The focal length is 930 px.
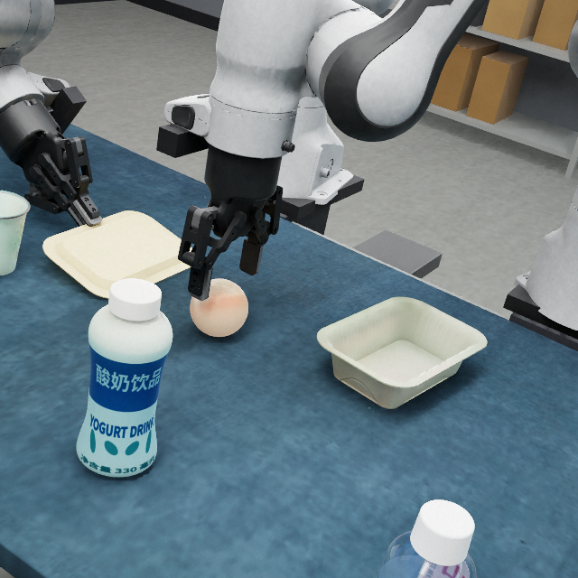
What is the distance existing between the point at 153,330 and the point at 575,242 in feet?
2.095

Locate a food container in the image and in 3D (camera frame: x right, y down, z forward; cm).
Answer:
(376, 338), at (9.9, 5.6, 105.3)

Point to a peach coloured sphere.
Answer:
[224,294]

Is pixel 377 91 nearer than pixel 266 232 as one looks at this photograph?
Yes

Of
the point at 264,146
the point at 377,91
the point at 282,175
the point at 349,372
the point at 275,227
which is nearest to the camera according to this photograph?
the point at 377,91

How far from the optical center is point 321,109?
4.471 feet

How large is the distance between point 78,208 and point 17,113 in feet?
0.446

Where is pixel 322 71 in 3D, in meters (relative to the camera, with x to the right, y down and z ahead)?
(0.030, -0.195, 0.833)

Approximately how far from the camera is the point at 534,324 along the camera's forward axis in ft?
3.962

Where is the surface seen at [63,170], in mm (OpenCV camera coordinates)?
(-278, -147, 1148)

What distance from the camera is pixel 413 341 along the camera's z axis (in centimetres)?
109.0

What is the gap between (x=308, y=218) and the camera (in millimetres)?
1437

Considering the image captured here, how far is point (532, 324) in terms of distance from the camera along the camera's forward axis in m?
1.209

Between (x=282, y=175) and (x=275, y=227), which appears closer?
(x=275, y=227)

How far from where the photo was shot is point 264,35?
0.846 meters

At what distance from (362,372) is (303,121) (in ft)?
1.698

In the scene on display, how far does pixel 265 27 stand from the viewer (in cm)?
84.3

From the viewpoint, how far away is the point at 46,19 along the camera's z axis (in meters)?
1.140

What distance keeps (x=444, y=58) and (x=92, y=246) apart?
491 mm
